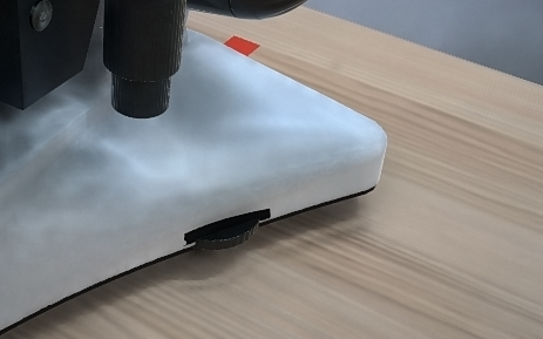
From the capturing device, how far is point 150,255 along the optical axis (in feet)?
1.058

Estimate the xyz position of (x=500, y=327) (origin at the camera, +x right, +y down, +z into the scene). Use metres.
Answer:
(0.096, 0.066, 0.346)

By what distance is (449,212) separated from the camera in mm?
403

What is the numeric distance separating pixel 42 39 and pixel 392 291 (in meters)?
0.182

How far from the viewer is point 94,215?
30.5cm

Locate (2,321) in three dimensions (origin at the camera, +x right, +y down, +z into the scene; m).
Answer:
(-0.096, 0.055, 0.285)

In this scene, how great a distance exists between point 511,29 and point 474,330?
1240 mm

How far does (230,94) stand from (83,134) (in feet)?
0.259

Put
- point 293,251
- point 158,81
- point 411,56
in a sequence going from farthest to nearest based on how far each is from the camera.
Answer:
point 411,56
point 293,251
point 158,81

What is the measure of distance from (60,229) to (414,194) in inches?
7.48

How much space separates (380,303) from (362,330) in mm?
19

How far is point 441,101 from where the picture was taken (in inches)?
19.22

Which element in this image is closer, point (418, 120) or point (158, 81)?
point (158, 81)

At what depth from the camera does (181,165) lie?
1.087ft

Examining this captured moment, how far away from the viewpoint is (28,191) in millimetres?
287

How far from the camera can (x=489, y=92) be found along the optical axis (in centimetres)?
50.5

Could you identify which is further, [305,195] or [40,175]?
[305,195]

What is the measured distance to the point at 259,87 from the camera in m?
0.375

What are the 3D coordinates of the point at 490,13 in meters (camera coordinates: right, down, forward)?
(0.392, -0.280, 1.453)

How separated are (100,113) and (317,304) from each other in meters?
0.120

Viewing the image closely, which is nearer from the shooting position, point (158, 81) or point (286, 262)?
point (158, 81)

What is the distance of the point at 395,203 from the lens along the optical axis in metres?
0.403

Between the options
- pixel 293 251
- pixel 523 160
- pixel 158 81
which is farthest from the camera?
pixel 523 160
